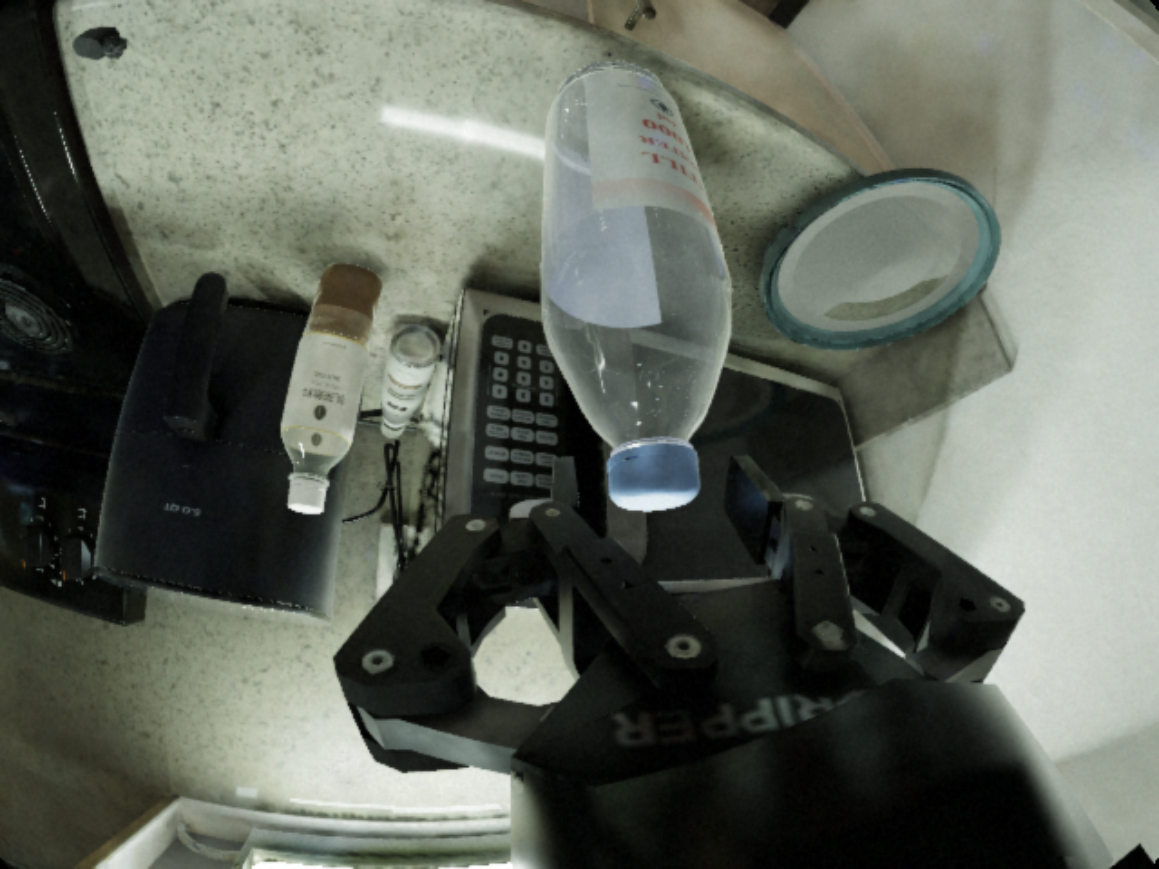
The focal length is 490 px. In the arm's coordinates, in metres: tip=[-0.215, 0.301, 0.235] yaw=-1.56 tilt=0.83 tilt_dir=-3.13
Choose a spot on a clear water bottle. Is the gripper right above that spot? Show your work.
Clear water bottle: pixel (602, 152)
Spot straight below the gripper: (609, 112)
Error right in the picture: about -0.013 m
Error up in the picture: about 0.037 m (measured parallel to the ground, though from here the point appears below the landing spot)
Picture right, in the arm's axes = (cos(yaw), sin(yaw)) = (cos(-1.56), sin(-1.56)) = (0.011, -1.000)
Picture up, in the arm's axes = (-sin(yaw), cos(yaw)) = (1.000, 0.011)
Move = error right * picture right + error up * picture up = -0.013 * (0.011, -1.000) + 0.037 * (1.000, 0.011) = (0.037, 0.013) m
Target = tip + move = (-0.215, 0.301) + (0.037, 0.013) = (-0.178, 0.314) m
Length of the move = sqrt(0.037^2 + 0.013^2) = 0.039 m
Lined up (within 0.02 m)? 0.039 >= 0.02, so no
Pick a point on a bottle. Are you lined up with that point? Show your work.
Bottle: pixel (335, 339)
Spot straight below the gripper: (609, 112)
Error right in the picture: about -0.210 m
Error up in the picture: about -0.141 m
Picture right, in the arm's axes = (cos(yaw), sin(yaw)) = (cos(-1.56), sin(-1.56)) = (0.011, -1.000)
Picture up, in the arm's axes = (-sin(yaw), cos(yaw)) = (1.000, 0.011)
Move = error right * picture right + error up * picture up = -0.210 * (0.011, -1.000) + (-0.141) * (1.000, 0.011) = (-0.143, 0.208) m
Target = tip + move = (-0.215, 0.301) + (-0.143, 0.208) = (-0.358, 0.509) m
Length of the move = sqrt((-0.143)^2 + 0.208^2) = 0.252 m
Lined up (within 0.02 m)? 0.252 >= 0.02, so no
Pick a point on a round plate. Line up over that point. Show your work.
Round plate: pixel (819, 274)
Spot straight below the gripper: (609, 112)
Error right in the picture: about 0.215 m
Error up in the picture: about -0.153 m
Picture right, in the arm's axes = (cos(yaw), sin(yaw)) = (cos(-1.56), sin(-1.56)) = (0.011, -1.000)
Picture up, in the arm's axes = (-sin(yaw), cos(yaw)) = (1.000, 0.011)
Move = error right * picture right + error up * picture up = 0.215 * (0.011, -1.000) + (-0.153) * (1.000, 0.011) = (-0.151, -0.217) m
Target = tip + move = (-0.215, 0.301) + (-0.151, -0.217) = (-0.366, 0.084) m
Length of the move = sqrt((-0.151)^2 + (-0.217)^2) = 0.264 m
Lined up before the move (within 0.02 m)? 0.264 >= 0.02, so no
